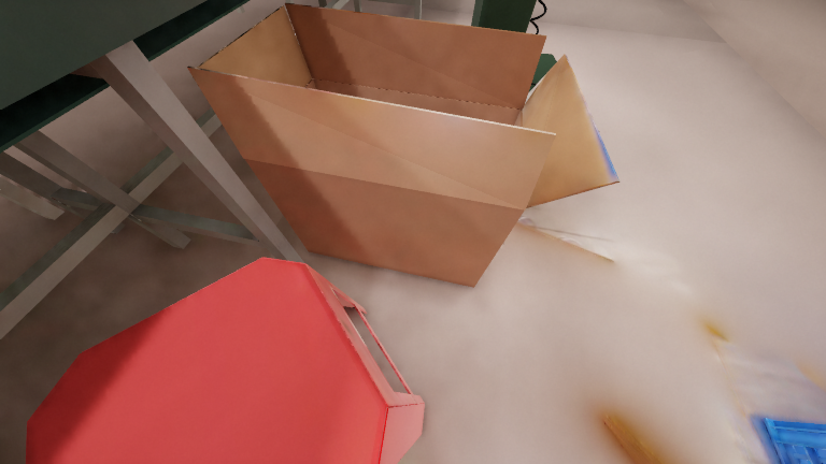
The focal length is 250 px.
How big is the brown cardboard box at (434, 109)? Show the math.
True size ≈ 72.0 cm
Opposite edges: (279, 210), (546, 37)
Size in pixels = √((546 - 279)² + (210 - 37)²) = 318 px
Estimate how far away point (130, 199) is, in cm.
71.7
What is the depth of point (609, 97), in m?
1.50
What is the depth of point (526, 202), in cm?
46.6
